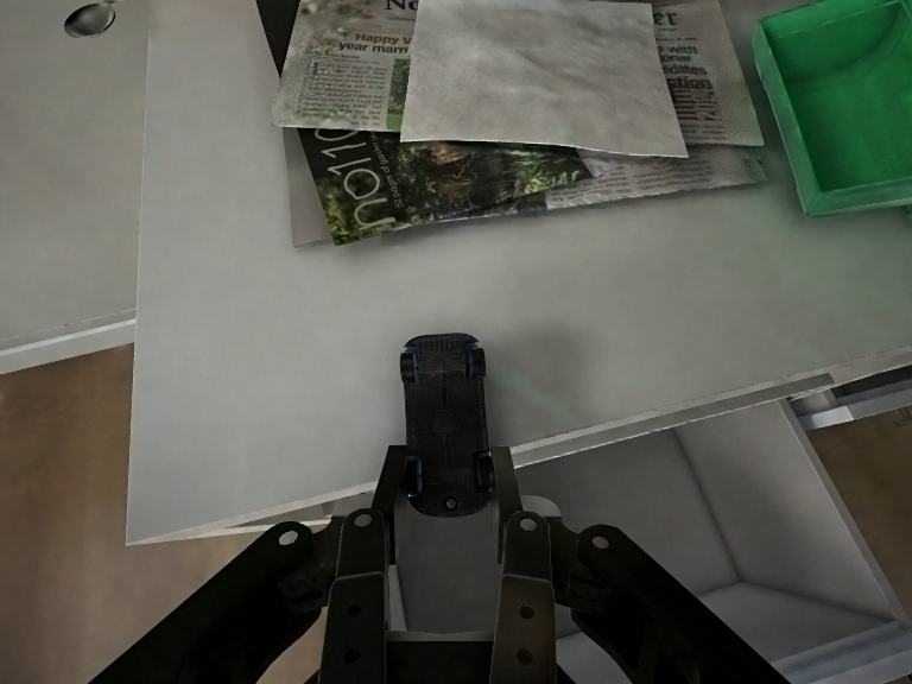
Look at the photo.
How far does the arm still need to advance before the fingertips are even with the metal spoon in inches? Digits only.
7.7
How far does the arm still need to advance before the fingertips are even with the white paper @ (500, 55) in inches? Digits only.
5.2
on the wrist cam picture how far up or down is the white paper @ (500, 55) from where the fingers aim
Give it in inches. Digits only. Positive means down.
-7.0
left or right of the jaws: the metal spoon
left
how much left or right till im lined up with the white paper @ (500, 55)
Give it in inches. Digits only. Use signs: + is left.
-1.1
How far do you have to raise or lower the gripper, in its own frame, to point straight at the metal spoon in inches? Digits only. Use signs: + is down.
-8.5
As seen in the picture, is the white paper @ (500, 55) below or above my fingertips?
above
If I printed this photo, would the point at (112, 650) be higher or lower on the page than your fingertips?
lower
